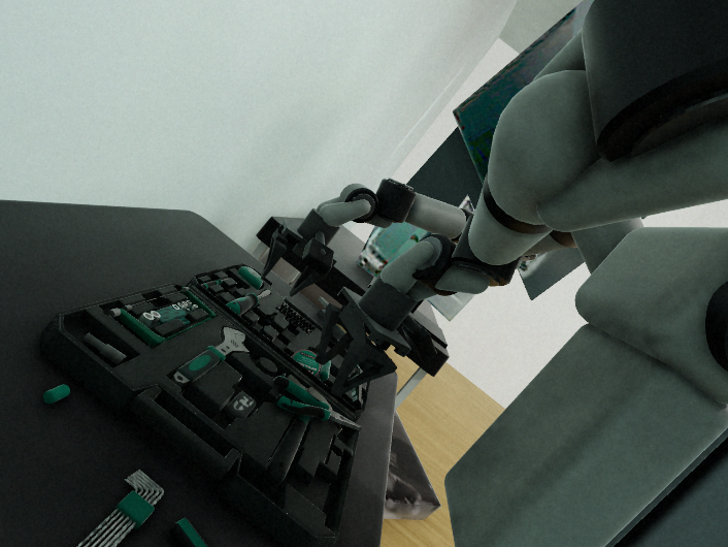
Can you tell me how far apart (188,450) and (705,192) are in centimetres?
43.1

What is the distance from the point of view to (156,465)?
1.294 ft

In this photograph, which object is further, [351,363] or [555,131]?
[351,363]

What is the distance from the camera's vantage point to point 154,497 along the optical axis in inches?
14.11

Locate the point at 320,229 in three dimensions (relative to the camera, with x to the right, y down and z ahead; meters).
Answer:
(-0.071, -0.071, 0.700)

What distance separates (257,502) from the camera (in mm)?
410

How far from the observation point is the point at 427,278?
47.1cm

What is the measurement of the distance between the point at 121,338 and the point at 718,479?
2.008ft

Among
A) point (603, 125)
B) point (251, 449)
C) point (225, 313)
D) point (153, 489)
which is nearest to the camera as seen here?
point (603, 125)

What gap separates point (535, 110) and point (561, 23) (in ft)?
6.545

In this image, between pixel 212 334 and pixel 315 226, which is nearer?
pixel 212 334

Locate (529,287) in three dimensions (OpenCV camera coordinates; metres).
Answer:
(0.729, 0.061, 1.949)

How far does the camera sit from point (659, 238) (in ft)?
1.497

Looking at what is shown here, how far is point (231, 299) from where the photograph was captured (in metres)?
0.743

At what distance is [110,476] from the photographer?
356 millimetres

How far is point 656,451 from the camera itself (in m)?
0.391

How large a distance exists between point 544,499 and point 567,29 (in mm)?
1977

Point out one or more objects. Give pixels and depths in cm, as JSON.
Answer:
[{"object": "hex keys", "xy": [136, 508], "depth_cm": 33.7}, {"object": "green handled long nose pliers", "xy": [322, 413], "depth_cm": 59.3}, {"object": "adjustable wrench", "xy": [233, 338], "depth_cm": 62.9}]
